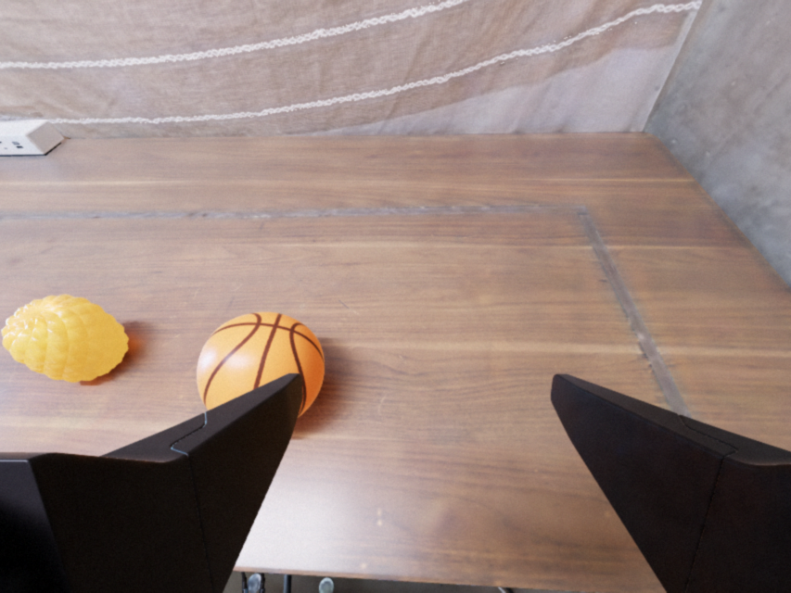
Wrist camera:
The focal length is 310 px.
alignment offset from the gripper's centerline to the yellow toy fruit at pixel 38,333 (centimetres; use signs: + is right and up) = (-36.7, -5.1)
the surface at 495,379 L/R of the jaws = right
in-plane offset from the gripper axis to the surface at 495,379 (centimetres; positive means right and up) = (10.4, -12.1)
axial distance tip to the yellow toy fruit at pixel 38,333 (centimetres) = 19.2
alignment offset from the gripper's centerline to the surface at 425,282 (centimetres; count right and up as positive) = (3.0, -2.8)
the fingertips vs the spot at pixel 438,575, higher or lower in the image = higher
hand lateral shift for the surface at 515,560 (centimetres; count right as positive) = 9.2
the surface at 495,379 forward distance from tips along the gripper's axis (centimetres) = 23.2
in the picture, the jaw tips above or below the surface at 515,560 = above
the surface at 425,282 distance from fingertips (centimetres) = 34.6
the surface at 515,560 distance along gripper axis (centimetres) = 11.1
